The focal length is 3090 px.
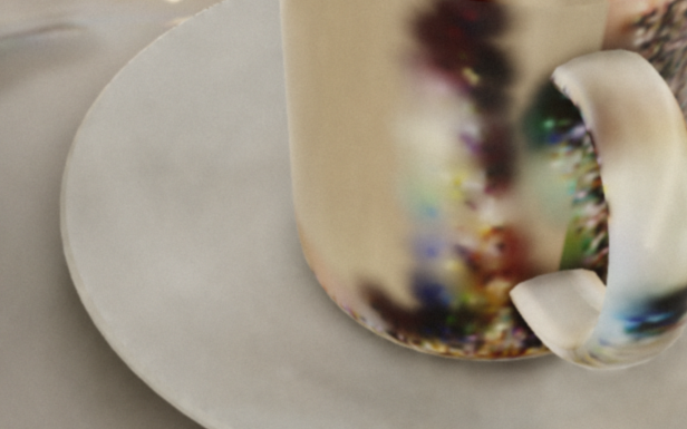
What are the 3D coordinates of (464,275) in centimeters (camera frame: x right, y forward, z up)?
(2.0, 51.4, -1.0)

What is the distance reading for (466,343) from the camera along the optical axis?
0.525 m

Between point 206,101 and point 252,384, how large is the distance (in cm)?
7.7

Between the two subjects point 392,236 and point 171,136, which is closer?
point 392,236

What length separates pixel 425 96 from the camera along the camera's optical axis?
48.9 centimetres

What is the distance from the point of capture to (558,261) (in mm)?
512

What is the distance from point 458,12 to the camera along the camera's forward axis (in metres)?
0.475

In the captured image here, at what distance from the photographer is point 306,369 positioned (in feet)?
1.726

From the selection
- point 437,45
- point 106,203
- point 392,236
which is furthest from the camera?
point 106,203

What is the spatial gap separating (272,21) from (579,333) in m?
0.123

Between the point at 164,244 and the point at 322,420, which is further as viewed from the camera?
the point at 164,244

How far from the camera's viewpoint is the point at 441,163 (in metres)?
0.497

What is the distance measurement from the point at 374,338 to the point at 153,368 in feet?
0.141

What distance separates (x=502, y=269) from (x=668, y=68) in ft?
0.151

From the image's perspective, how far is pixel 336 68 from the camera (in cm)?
49.8

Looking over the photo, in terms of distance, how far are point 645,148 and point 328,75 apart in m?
0.061

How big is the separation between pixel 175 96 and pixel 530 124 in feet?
0.338

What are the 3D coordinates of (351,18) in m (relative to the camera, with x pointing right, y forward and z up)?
(0.001, 0.487, 0.031)

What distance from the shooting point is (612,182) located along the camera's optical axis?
1.525ft

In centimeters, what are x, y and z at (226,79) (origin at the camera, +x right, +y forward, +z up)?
(-2.2, 57.8, 2.5)

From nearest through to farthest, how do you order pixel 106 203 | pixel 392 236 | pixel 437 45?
pixel 437 45
pixel 392 236
pixel 106 203

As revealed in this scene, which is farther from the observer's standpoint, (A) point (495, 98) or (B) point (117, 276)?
(B) point (117, 276)

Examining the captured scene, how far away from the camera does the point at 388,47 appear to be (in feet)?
1.593
